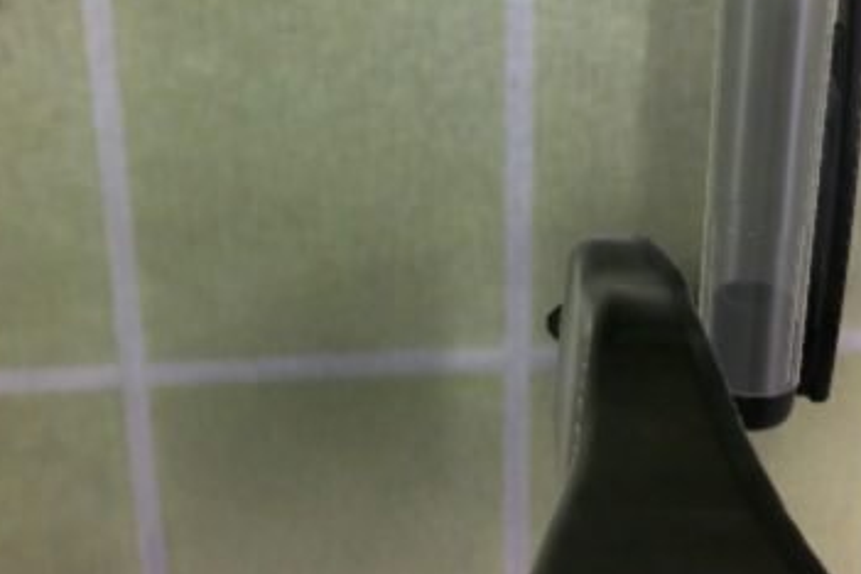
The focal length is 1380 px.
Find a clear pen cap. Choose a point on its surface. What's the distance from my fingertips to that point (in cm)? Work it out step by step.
Where the fingertips would meet: pixel (806, 319), depth ≈ 11.8 cm
Clear pen cap: pixel (746, 312), depth ≈ 12.8 cm
Forward = object depth - fingertip depth = 12.8 - 11.8 = 1.0 cm
Right of the fingertips ≈ -0.2 cm
Down from the fingertips ≈ 0.0 cm
Total distance = √(forward² + right² + down²) = √(1.0² + (-0.2)² + 0.0²) = 1.0 cm
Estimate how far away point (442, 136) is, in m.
0.13
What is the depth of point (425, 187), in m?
0.13
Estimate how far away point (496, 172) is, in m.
0.13
